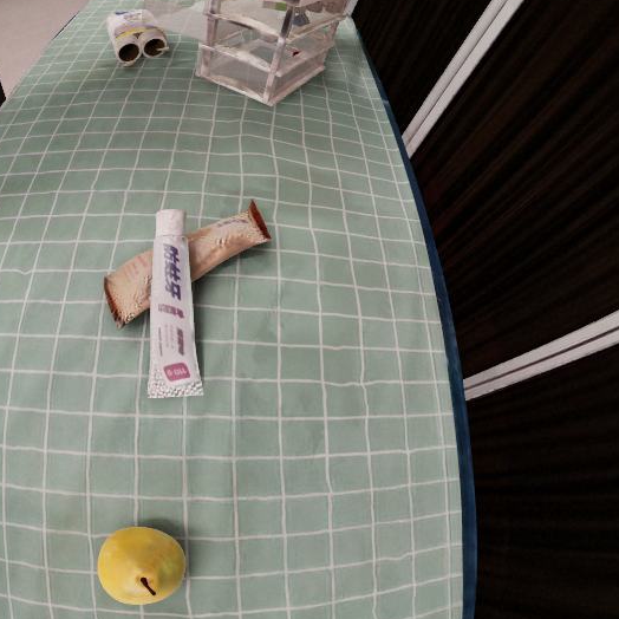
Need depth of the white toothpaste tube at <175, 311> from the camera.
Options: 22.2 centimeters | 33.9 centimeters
33.9 centimeters
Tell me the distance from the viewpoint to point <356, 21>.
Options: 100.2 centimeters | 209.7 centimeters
100.2 centimeters
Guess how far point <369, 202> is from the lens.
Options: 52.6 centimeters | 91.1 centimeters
52.6 centimeters
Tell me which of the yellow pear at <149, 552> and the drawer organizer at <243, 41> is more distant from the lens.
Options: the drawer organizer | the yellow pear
the drawer organizer
